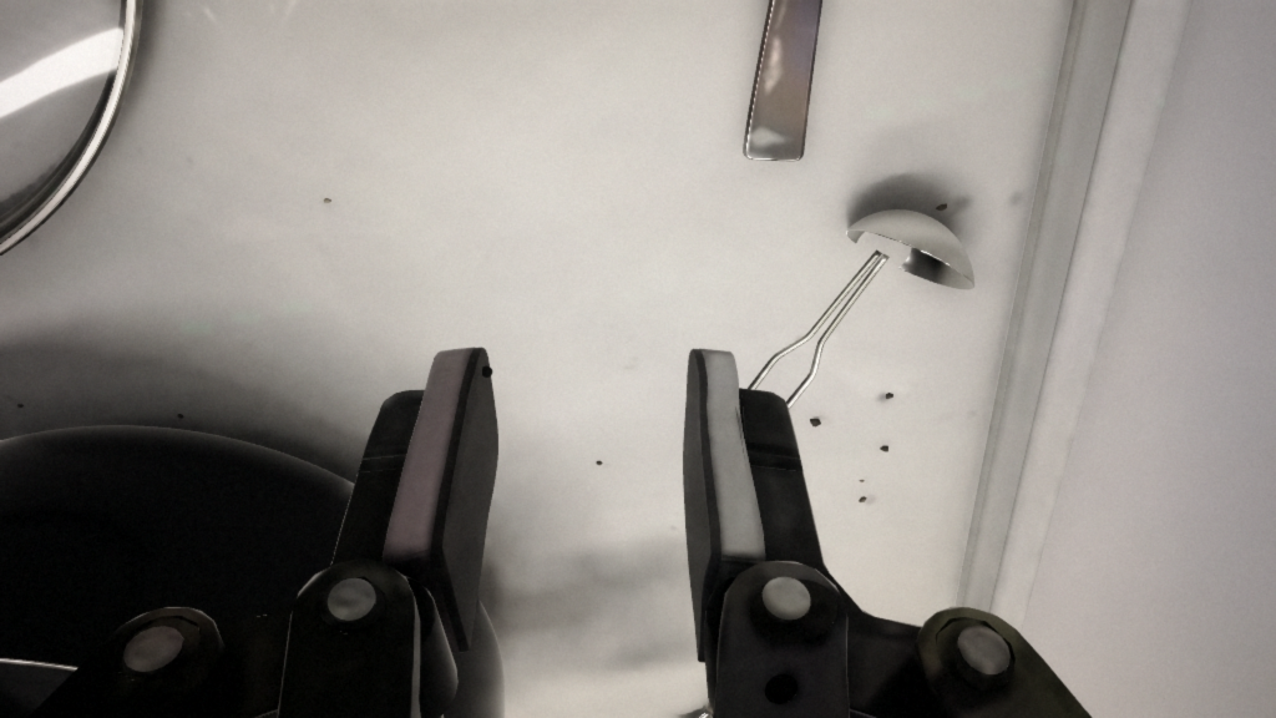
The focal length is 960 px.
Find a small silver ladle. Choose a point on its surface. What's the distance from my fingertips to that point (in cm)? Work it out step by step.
Where the fingertips would meet: at (592, 398), depth ≈ 13.9 cm
Small silver ladle: at (948, 263), depth ≈ 24.8 cm
Forward = object depth − fingertip depth = 24.8 − 13.9 = 10.9 cm
Right of the fingertips ≈ 8.7 cm
Down from the fingertips ≈ -3.1 cm
Distance = √(forward² + right² + down²) = √(10.9² + 8.7² + (-3.1)²) = 14.3 cm
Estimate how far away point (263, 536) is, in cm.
27.8
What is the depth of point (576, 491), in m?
0.345
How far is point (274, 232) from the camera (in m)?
0.277
